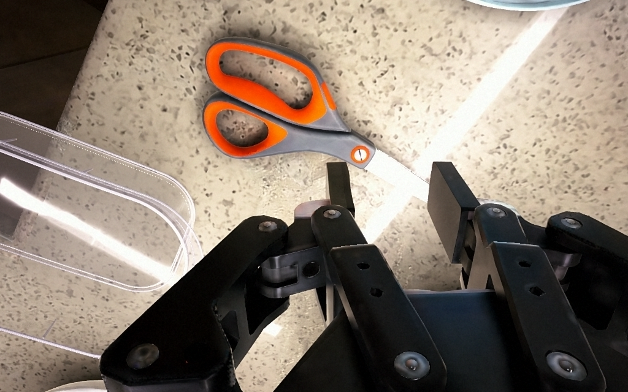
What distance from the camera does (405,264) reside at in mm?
318

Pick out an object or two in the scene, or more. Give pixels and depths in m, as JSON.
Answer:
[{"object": "orange handled scissors", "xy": [341, 144], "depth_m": 0.266}]

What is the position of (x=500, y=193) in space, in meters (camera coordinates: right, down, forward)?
(0.127, -0.001, 0.293)

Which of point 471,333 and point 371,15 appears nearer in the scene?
point 471,333

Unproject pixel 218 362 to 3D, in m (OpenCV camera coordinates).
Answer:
(-0.017, 0.030, 0.077)

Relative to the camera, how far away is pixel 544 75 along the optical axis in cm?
25.9

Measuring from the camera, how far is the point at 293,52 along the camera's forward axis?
0.245 meters

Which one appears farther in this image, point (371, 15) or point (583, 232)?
point (371, 15)

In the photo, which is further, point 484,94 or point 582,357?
point 484,94

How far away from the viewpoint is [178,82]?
10.32 inches

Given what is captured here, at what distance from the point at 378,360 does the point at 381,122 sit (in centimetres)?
21.6

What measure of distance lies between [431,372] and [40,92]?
62.3 cm

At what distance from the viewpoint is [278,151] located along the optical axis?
0.266 metres

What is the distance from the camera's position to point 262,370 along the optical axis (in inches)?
14.43

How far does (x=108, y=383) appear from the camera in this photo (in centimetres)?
7.6

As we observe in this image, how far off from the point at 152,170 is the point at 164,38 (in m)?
0.086

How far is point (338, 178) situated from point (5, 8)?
786 millimetres

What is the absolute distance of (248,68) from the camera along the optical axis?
25.8cm
